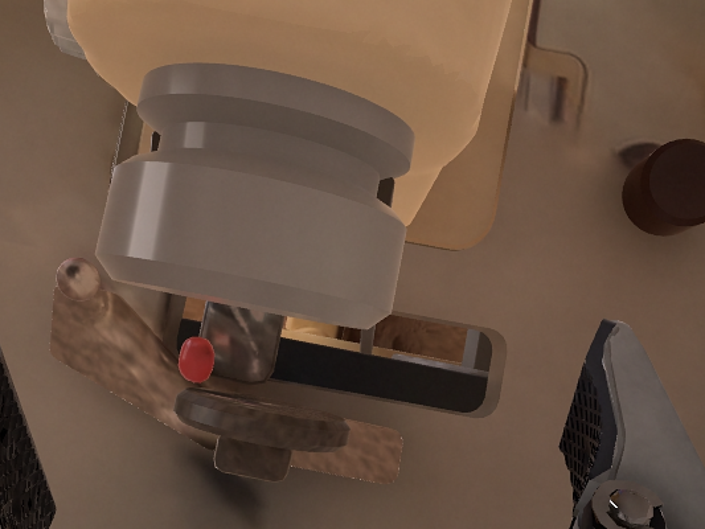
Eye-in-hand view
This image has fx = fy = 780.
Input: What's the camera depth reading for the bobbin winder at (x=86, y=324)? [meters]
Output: Roughly 0.356m
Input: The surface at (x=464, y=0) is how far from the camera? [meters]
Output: Roughly 0.160m
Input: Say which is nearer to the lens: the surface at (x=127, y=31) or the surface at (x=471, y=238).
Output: The surface at (x=127, y=31)
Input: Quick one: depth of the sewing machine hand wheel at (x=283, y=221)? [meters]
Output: Roughly 0.160m
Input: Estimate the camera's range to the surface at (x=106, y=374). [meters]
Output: Roughly 0.355m
